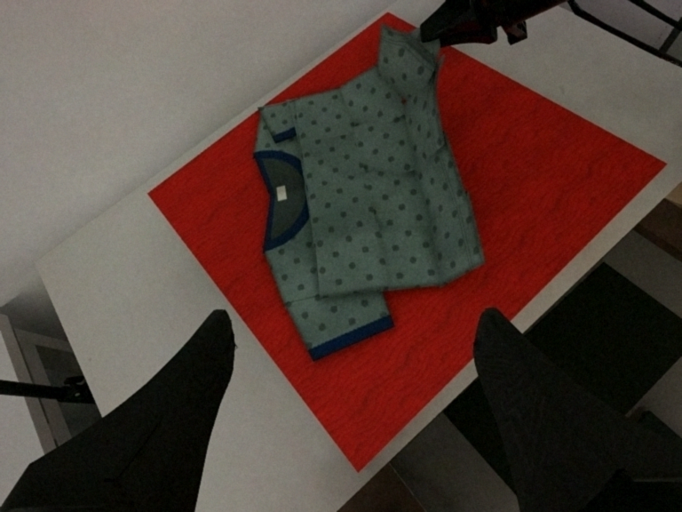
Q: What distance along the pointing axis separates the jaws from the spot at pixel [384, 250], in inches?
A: 10.9in
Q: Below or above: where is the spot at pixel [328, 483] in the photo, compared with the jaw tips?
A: Below
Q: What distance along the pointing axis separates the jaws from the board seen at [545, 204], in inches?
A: 12.2in
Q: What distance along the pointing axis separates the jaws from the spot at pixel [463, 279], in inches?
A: 9.5in
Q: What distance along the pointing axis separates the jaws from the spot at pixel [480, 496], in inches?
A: 4.2in
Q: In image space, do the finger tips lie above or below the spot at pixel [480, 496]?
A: Above
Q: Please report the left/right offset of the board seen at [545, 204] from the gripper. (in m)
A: Right 0.239m
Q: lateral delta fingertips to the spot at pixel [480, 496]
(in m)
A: Right 0.158m
